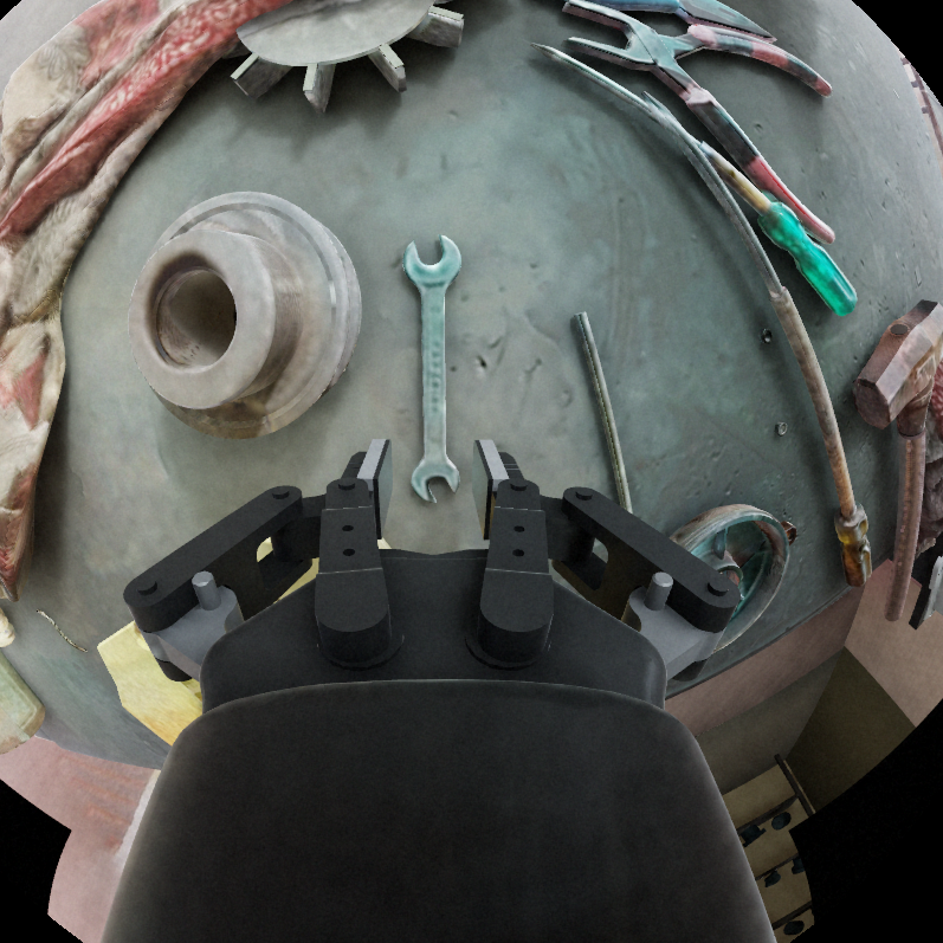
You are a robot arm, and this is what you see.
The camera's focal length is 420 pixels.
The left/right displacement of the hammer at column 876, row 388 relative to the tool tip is 27 cm right.
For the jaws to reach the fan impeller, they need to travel 4 cm left, 19 cm up and 2 cm forward.
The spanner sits 4 cm from the gripper's fingertips.
